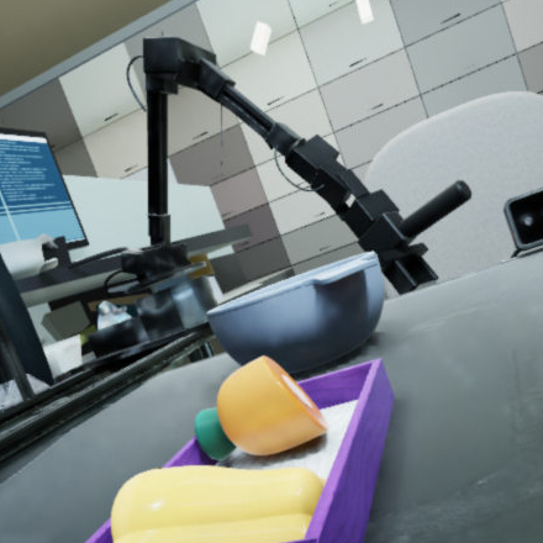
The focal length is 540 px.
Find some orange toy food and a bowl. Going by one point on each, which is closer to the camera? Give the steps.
Orange toy food: pixel (263, 416), depth ~ 18.5 cm
Bowl: pixel (298, 306), depth ~ 30.8 cm
Depths: 18.5 < 30.8
Answer: orange toy food
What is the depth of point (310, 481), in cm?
13.6
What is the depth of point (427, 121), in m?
1.08
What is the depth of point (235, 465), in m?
0.20
